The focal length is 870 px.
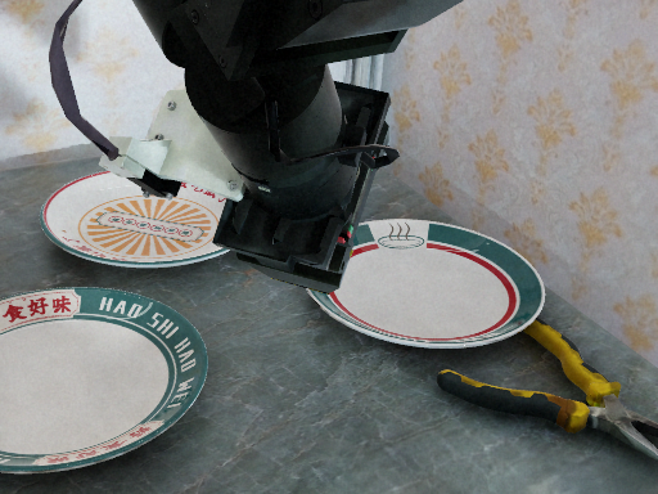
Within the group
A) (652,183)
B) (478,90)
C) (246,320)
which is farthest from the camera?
(478,90)

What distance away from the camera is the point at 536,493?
19.33 inches

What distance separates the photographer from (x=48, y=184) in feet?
2.611

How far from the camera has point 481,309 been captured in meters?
0.640

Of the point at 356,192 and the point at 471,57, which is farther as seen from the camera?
the point at 471,57

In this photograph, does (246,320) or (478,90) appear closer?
(246,320)

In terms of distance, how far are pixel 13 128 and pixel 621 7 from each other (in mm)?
544

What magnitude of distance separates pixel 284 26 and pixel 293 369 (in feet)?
1.076

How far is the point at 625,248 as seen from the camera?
708mm

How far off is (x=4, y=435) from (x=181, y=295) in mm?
185

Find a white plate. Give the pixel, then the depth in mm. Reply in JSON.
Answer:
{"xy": [402, 278], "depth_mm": 672}

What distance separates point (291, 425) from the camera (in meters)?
0.529

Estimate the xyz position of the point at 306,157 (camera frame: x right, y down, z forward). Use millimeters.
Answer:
(-9, -37, 360)

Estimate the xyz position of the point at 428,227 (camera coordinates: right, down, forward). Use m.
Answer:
(0.083, -0.017, 0.723)

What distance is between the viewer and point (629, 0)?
0.658 metres

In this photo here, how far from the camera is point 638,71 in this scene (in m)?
0.663

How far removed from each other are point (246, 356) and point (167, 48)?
0.875ft

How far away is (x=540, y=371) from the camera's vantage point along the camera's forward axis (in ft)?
1.942
